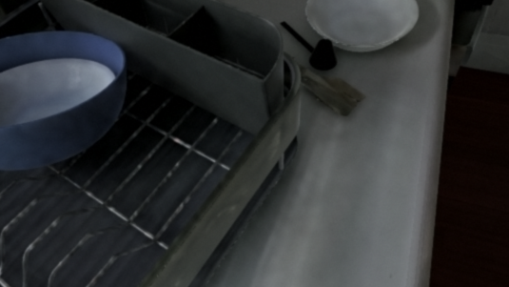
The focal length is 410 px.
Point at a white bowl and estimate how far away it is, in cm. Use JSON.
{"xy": [351, 0], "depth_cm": 55.6}
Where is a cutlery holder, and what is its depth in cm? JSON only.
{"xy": [213, 27], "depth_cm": 37.7}
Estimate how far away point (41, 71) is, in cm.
42.1
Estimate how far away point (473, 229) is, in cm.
126.0
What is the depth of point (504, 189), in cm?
133.1
